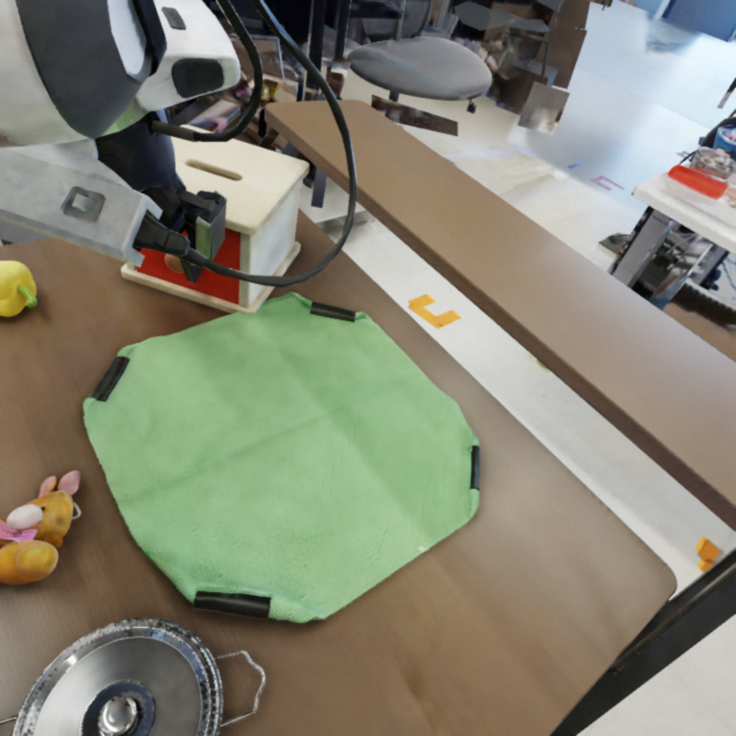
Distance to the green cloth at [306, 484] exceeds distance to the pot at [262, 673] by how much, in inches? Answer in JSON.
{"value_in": 4.6}
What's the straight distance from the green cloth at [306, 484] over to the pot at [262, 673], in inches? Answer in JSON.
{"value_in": 5.6}
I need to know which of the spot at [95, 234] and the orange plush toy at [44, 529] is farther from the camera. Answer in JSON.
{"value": "orange plush toy at [44, 529]"}
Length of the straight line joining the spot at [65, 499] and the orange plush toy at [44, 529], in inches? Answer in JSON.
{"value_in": 1.0}
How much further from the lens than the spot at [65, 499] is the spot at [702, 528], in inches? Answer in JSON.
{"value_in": 39.7}
